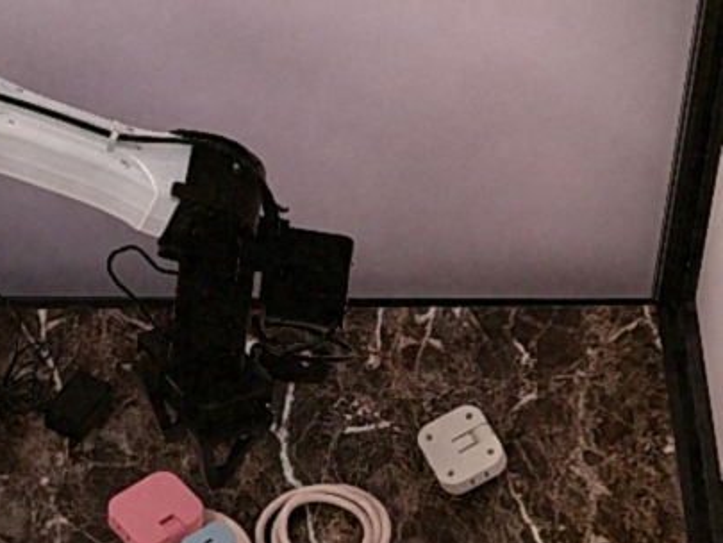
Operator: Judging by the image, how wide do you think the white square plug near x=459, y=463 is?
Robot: 6cm
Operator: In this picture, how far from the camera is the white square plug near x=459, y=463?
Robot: 320cm
